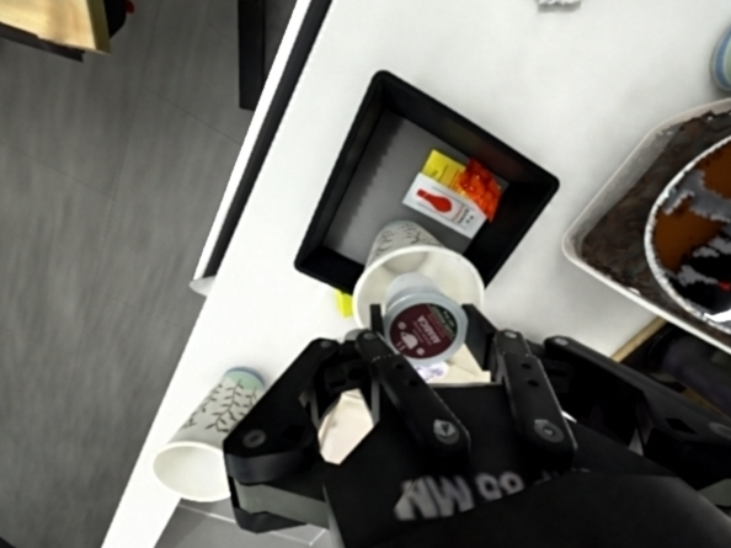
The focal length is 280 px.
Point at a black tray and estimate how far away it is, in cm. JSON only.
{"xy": [357, 203], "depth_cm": 28.3}
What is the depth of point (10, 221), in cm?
114.5
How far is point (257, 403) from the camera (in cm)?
8.5
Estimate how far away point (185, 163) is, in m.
1.06
